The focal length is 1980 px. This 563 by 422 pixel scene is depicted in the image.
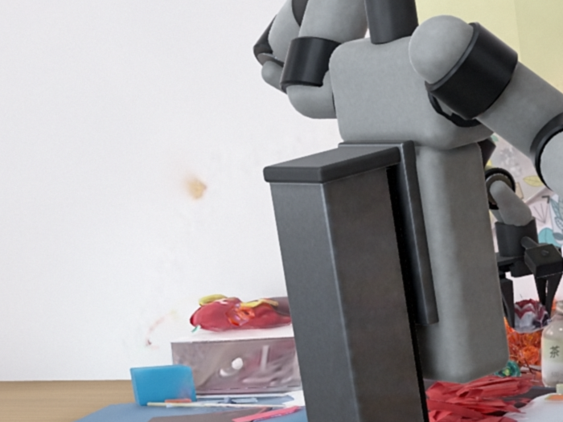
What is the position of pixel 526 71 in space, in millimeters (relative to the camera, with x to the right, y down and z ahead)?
(276, -157, 2238)

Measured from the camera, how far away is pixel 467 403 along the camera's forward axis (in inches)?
104.45

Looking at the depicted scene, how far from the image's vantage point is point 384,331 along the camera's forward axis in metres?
2.297

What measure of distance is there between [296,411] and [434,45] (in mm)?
843

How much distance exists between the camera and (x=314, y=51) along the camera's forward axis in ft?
8.025

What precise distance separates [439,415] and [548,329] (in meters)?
0.304

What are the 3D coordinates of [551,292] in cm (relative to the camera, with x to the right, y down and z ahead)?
(37.1, 11.2, 272.0)

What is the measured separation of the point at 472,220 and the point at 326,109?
9.68 inches

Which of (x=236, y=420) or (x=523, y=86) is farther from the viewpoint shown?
(x=236, y=420)

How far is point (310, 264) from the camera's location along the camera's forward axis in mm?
2283

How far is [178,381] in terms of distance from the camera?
3132 millimetres

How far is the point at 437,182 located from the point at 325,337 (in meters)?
0.222

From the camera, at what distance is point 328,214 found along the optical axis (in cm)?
224.2

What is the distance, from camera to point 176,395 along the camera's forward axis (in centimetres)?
313.8

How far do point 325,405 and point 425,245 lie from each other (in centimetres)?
22.1

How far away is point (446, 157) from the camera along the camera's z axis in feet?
7.562

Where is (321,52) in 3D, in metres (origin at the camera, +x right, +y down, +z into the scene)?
(0.049, -0.195, 2.444)

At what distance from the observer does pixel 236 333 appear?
3.159 meters

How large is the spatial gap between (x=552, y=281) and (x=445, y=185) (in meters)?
0.464
